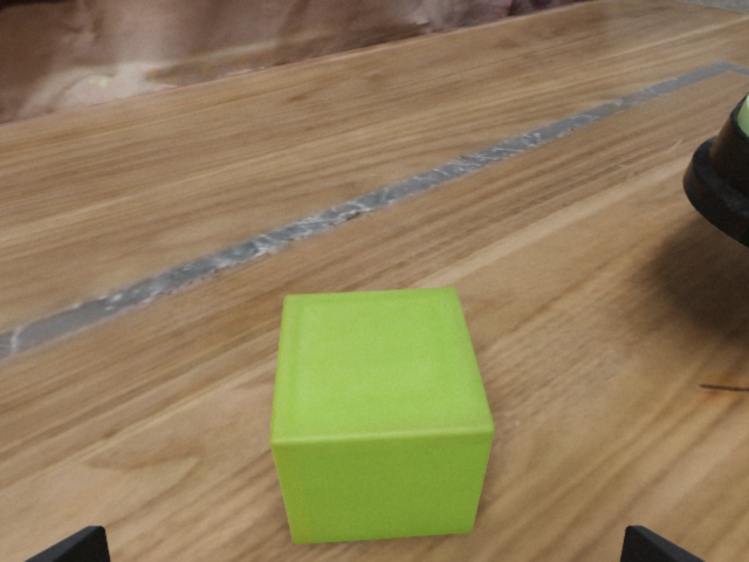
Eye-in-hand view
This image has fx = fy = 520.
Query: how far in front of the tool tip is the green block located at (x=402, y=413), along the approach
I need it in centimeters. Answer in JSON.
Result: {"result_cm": 3.2}
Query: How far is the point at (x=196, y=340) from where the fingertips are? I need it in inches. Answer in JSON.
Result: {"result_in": 5.8}
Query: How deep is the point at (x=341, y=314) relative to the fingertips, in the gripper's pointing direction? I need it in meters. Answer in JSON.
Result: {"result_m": 0.067}
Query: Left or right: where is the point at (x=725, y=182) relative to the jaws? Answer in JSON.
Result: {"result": "right"}
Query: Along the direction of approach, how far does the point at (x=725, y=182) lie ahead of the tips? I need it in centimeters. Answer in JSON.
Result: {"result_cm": 8.3}
